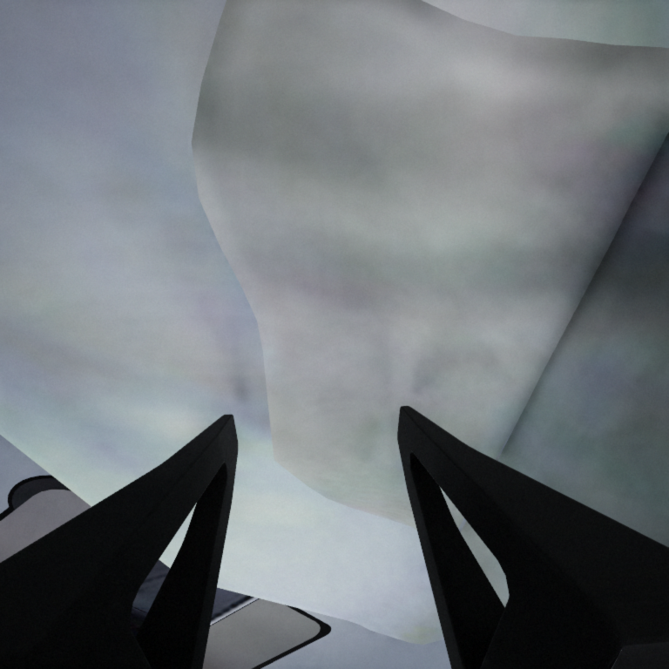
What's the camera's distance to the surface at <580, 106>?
~89 mm
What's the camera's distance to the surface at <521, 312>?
~114 mm
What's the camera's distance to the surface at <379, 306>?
~108 mm
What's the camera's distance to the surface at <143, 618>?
~181 mm
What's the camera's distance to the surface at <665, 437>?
~85 mm
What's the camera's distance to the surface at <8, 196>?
~86 mm
